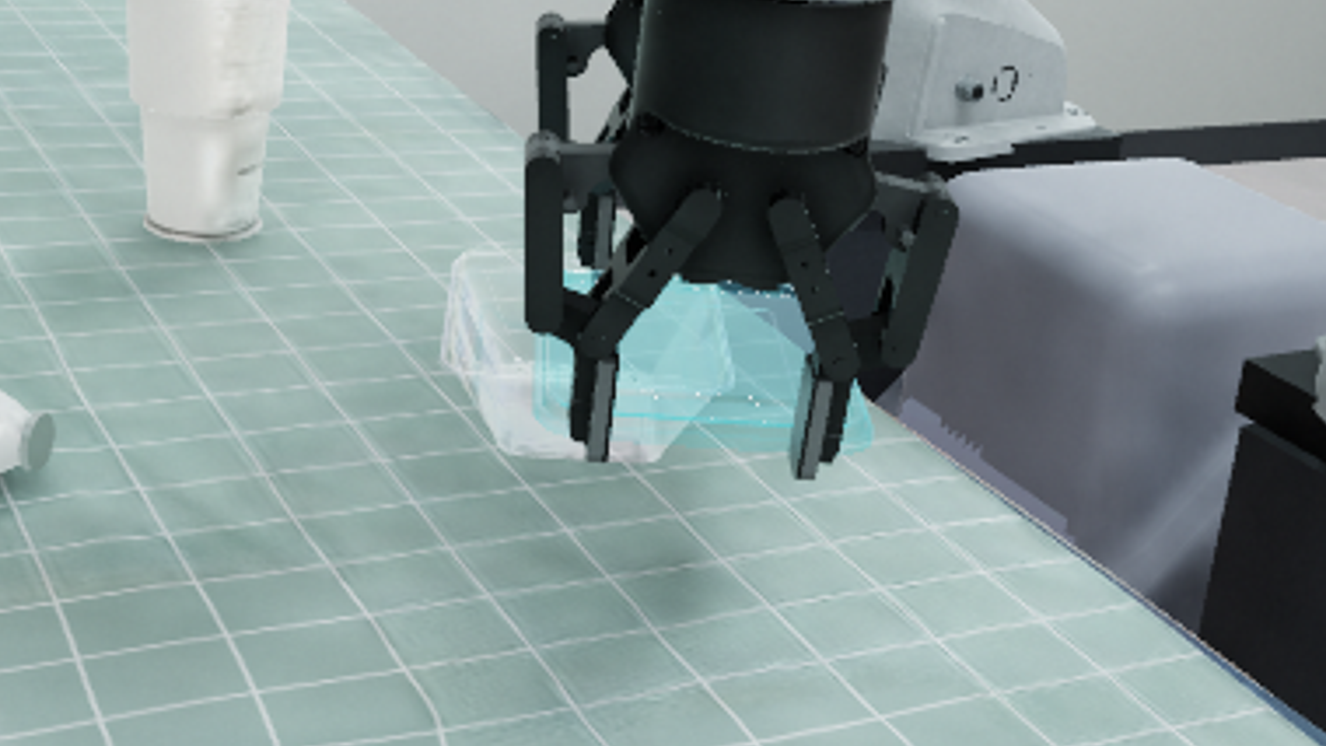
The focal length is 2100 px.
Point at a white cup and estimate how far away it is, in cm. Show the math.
Position in the image: (208, 110)
Endpoints: (133, 101), (279, 101)
Size in the image = 279 - 133 = 146 px
True size ~ 7.0 cm
Distance = focal length * true size / size in the image = 2100 * 7.0 / 146 = 100.7 cm
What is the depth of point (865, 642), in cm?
75.3
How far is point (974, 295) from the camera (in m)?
1.199
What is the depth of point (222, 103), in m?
1.028
